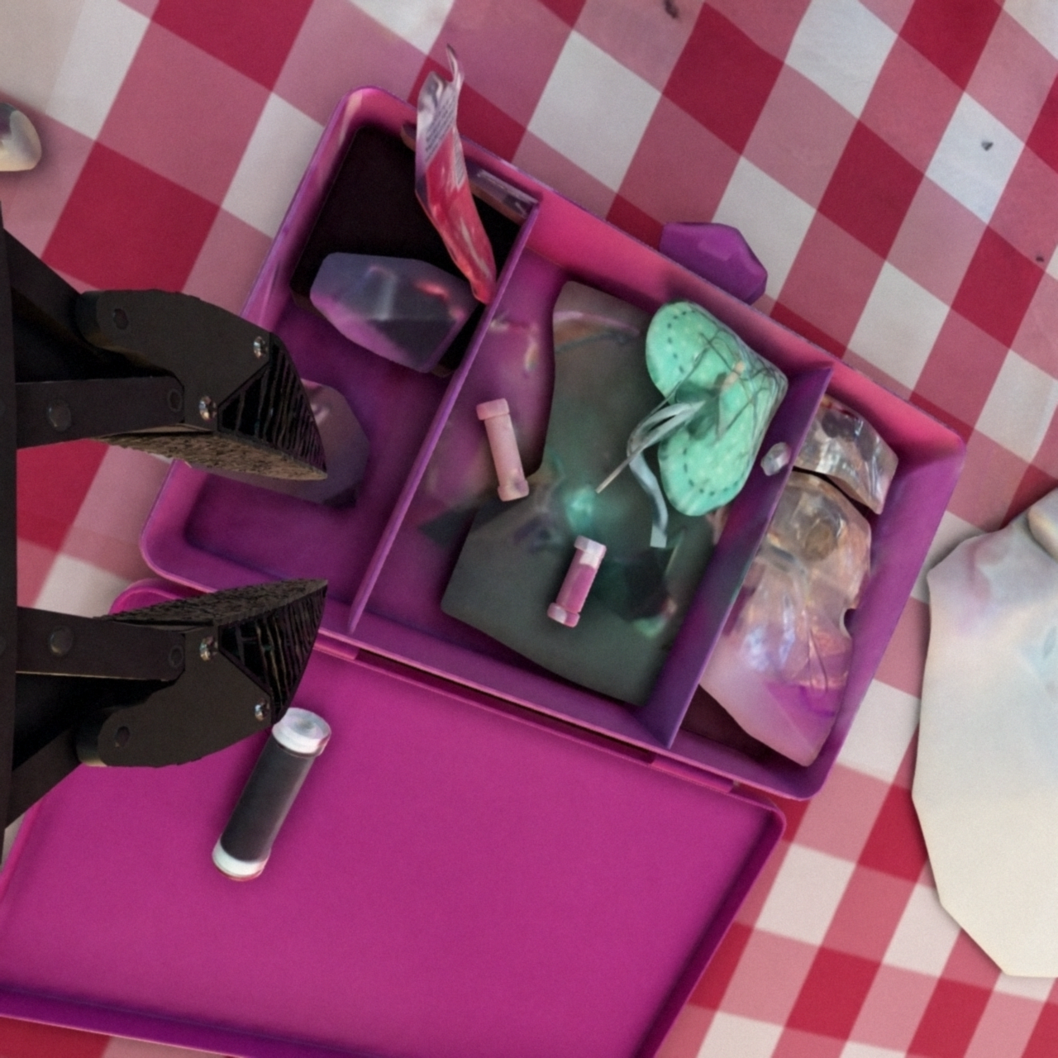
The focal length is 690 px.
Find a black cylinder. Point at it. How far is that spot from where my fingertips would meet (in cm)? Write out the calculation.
Where the fingertips would meet: at (312, 529), depth ≈ 19.9 cm
Black cylinder: at (246, 848), depth ≈ 24.4 cm
Forward = object depth − fingertip depth = 24.4 − 19.9 = 4.5 cm
Right of the fingertips ≈ -3.7 cm
Down from the fingertips ≈ 11.3 cm
Straight-line distance = √(forward² + right² + down²) = √(4.5² + (-3.7)² + 11.3²) = 12.7 cm
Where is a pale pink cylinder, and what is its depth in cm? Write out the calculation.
Position in the image: (498, 437)
Edges: (490, 401), (515, 499)
Apparent span = √((515 − 490)² + (499 − 401)²) = 101 px
Physical span ≈ 4.0 cm
Distance = focal length × physical span / apparent span = 690 × 4.0 / 101 = 27.3 cm
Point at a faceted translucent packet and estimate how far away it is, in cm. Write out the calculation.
Position in the image: (397, 321)
Edges: (320, 267), (457, 335)
Apparent span = √((457 − 320)² + (335 − 267)²) = 153 px
Physical span ≈ 5.0 cm
Distance = focal length × physical span / apparent span = 690 × 5.0 / 153 = 22.5 cm
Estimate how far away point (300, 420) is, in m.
0.17
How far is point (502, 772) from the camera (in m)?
0.28
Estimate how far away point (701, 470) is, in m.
0.26
